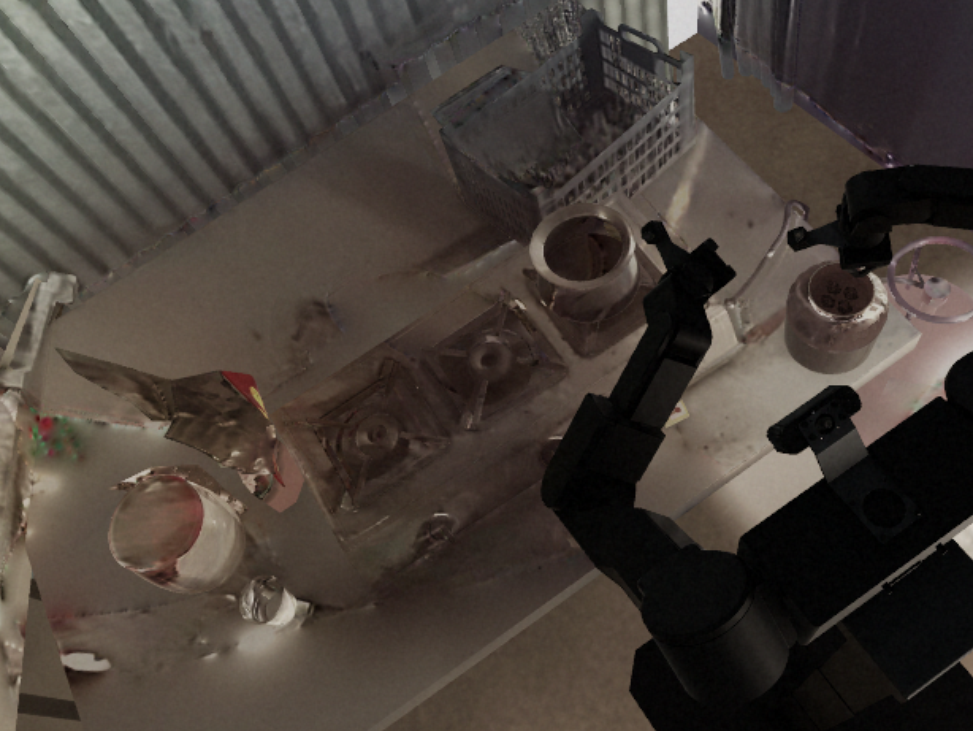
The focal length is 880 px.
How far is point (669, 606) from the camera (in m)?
0.888
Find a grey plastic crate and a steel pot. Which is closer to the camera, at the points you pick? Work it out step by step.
Grey plastic crate: at (572, 157), depth: about 185.6 cm
Steel pot: at (566, 251), depth: about 153.5 cm
Comparison: 153.5 < 185.6
Closer to the camera: steel pot
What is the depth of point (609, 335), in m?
1.565
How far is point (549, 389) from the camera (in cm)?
148.7
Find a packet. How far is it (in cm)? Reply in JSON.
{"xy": [217, 416], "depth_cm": 143.9}
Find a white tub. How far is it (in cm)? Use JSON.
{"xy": [221, 547], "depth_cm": 150.2}
